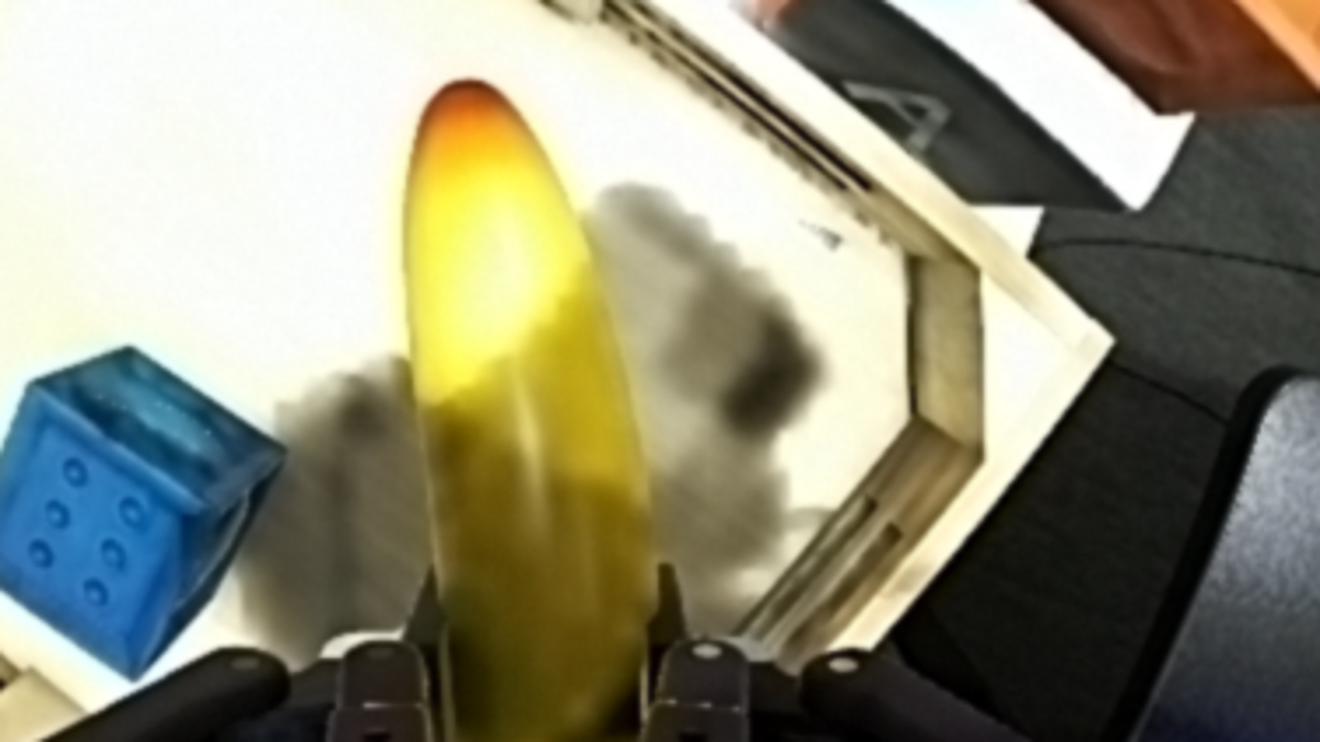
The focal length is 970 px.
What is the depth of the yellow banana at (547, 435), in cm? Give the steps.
Real size ≈ 3.3 cm
Endpoints: (420, 444), (636, 429)
Size in pixels = √((636 − 420)² + (444 − 429)²) = 217 px
Depth = focal length × real size ÷ size in pixels = 970 × 3.3 ÷ 217 = 14.8 cm
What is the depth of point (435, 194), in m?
0.14
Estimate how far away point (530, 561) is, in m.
0.14
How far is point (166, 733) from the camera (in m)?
0.10
